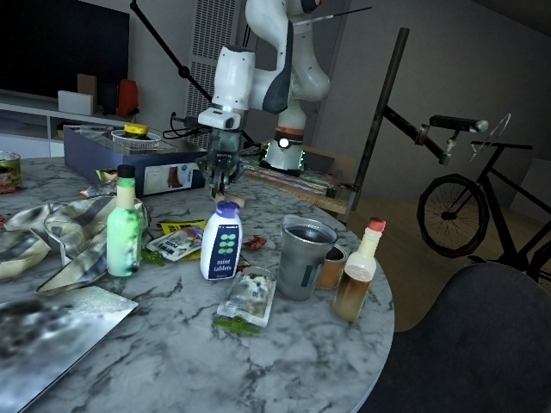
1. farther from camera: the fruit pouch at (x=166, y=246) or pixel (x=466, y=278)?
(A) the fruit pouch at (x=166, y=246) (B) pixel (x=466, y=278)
(B) pixel (x=466, y=278)
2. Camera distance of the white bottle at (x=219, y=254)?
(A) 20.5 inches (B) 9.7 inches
(A) 20.5 inches
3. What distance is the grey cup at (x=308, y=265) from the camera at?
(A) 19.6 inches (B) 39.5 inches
(A) 19.6 inches
